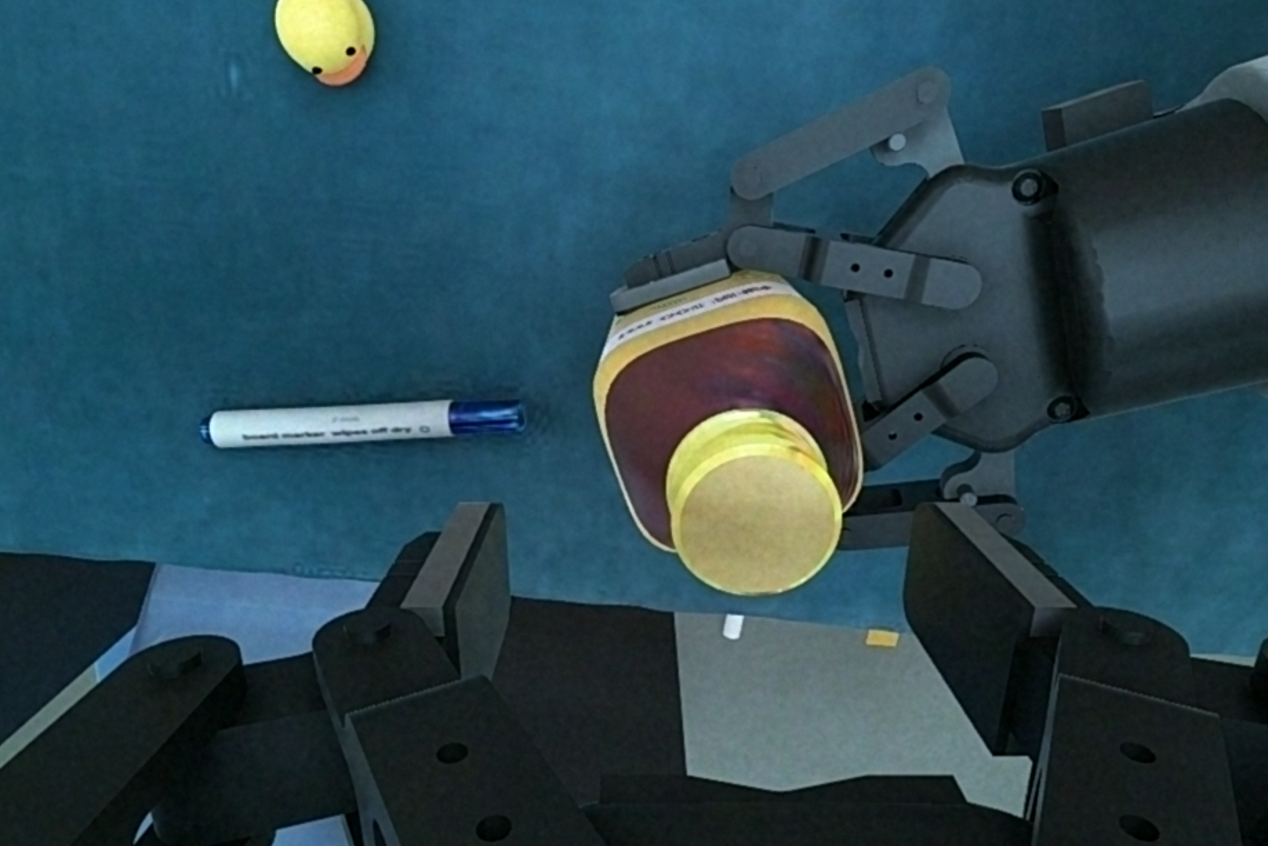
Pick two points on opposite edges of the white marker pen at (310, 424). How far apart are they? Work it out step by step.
Actual size: about 11.4 cm
Opposite edges: (200, 430), (448, 418)
Size in the image = sqrt((448 - 200)^2 + (430 - 418)^2) = 248 px
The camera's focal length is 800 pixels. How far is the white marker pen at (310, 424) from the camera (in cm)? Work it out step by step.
Depth = focal length * actual size / size in the image = 800 * 11.4 / 248 = 36.8 cm
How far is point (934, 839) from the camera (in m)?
0.062
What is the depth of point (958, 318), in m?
0.225
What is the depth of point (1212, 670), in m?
0.091
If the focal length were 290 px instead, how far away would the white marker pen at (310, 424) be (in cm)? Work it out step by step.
Depth = focal length * actual size / size in the image = 290 * 11.4 / 248 = 13.3 cm
